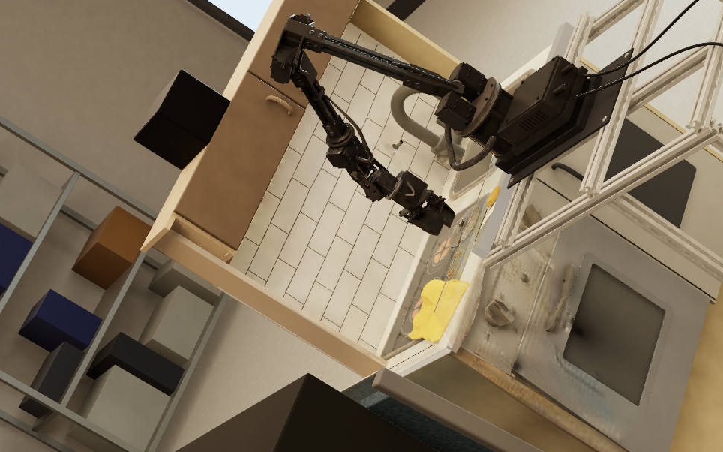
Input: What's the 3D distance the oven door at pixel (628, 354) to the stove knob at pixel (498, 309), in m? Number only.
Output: 0.27
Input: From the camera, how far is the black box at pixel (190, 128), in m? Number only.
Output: 2.34
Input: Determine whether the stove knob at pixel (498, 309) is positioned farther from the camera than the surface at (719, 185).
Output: no
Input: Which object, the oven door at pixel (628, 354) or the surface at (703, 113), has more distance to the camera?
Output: oven door at pixel (628, 354)
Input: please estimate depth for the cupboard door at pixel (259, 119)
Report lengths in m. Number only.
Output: 2.41
